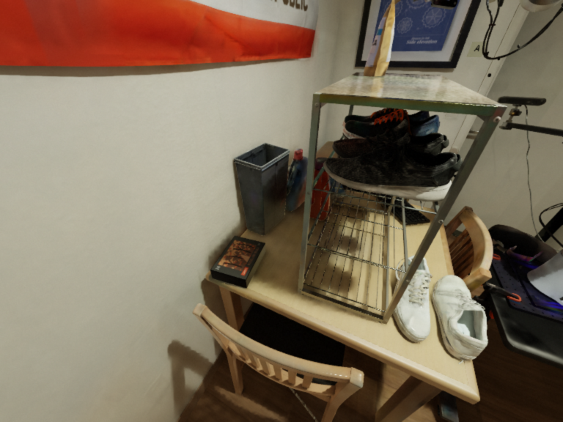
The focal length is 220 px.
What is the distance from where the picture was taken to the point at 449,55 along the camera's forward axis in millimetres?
1374

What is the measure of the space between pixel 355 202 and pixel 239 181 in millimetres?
700

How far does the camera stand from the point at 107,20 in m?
0.387

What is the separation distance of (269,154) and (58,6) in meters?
0.744

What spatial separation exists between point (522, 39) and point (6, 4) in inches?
95.01

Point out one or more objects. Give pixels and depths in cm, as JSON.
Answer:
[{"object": "gray container", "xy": [272, 161], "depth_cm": 84.2}, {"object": "black box", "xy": [252, 251], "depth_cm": 87.5}, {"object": "dark shoe", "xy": [411, 166], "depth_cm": 46.3}, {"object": "metal shoe rack", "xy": [346, 89], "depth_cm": 47.3}, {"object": "wooden chair", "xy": [481, 239], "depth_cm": 87.9}]

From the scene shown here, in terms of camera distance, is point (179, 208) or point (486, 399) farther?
point (486, 399)

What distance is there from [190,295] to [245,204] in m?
0.422

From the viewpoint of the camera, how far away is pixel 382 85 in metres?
0.532

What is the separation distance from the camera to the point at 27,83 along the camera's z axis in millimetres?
342

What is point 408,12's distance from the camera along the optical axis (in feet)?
4.440

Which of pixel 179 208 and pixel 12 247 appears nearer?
pixel 12 247

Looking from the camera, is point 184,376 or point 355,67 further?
point 355,67

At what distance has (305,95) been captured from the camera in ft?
4.416

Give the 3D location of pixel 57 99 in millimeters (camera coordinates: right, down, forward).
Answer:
(-386, -193, 377)

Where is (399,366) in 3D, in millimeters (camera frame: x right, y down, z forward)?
(331, 438, 615)

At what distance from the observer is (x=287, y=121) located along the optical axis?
1220 mm

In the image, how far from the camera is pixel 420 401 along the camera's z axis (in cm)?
77.3
